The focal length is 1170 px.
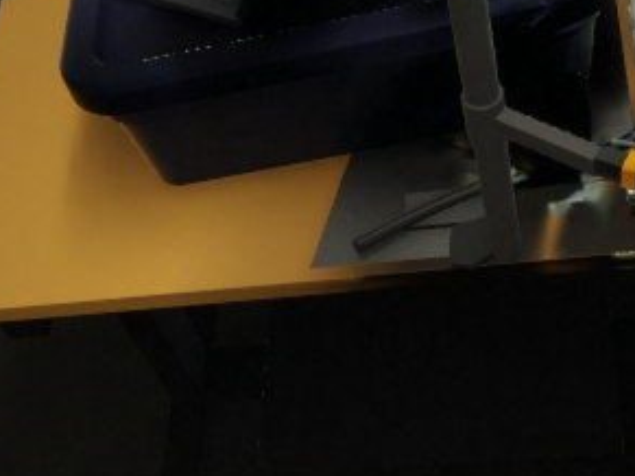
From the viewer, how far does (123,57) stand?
55.13 inches

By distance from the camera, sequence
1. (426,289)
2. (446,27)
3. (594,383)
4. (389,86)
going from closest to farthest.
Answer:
(446,27)
(389,86)
(594,383)
(426,289)

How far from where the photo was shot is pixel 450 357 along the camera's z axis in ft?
6.555

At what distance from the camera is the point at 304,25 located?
1361 mm

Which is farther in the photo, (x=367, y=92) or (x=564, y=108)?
(x=367, y=92)

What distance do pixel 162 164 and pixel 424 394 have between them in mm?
701

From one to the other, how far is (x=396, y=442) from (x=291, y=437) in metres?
0.180

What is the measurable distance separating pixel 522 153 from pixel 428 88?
0.449 ft

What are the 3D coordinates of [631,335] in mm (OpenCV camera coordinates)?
(548, 170, 2048)

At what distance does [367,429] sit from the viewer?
195.0 centimetres

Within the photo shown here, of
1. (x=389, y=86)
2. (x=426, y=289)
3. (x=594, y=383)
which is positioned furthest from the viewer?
(x=426, y=289)

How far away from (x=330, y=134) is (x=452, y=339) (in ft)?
2.192

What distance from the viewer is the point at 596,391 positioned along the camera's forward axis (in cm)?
189.9

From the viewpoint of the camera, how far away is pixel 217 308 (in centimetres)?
231.7

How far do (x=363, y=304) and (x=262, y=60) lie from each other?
2.845ft

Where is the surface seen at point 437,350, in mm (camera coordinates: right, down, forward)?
(206, 194, 2011)

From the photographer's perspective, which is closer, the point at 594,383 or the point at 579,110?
the point at 579,110

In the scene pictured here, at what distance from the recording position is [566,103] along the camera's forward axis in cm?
129.3

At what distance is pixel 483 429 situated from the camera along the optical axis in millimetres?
1904

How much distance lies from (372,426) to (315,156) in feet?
2.045

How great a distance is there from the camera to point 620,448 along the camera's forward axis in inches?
74.87

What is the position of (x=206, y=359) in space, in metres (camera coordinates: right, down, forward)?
(-0.212, 0.231, 2.218)
